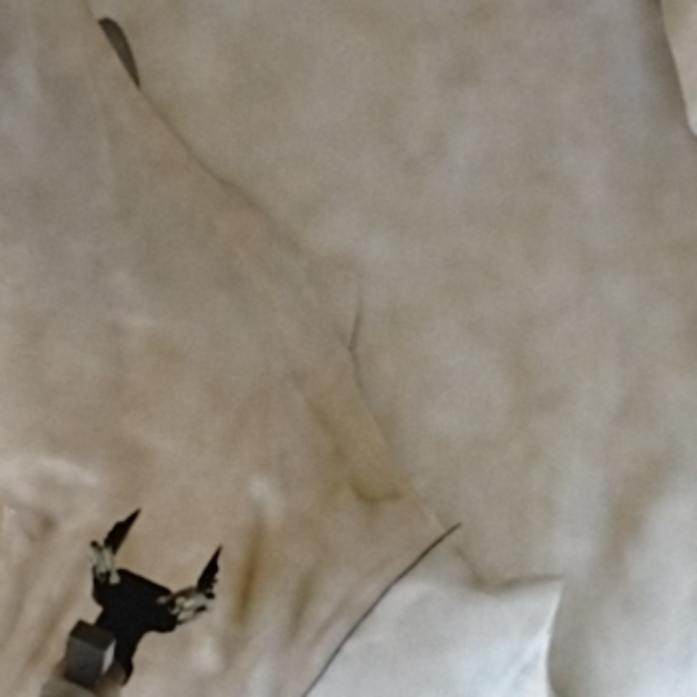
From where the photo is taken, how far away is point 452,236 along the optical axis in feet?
14.96

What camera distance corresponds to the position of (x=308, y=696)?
406.5 centimetres

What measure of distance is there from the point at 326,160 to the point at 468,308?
0.27 meters

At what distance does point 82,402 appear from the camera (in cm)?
431.4

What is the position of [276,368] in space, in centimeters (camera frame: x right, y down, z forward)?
(-7.9, 2.2, 436.4)

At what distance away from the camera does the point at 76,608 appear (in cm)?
421.0

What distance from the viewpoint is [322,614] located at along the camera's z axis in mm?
4110

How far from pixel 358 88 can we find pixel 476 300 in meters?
0.33

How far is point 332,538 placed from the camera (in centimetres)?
419.6

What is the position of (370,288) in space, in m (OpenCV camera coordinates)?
(0.025, -0.069, 4.548)

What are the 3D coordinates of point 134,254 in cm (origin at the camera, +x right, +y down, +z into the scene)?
(-23.9, -10.5, 443.6)

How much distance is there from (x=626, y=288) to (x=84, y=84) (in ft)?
2.19

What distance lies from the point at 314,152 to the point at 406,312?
0.25m

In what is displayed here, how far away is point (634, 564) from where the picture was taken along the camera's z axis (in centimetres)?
432.6

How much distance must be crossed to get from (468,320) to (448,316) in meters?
0.02

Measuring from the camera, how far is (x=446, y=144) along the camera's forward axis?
4629 mm

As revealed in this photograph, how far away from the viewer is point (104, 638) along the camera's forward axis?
374.9cm
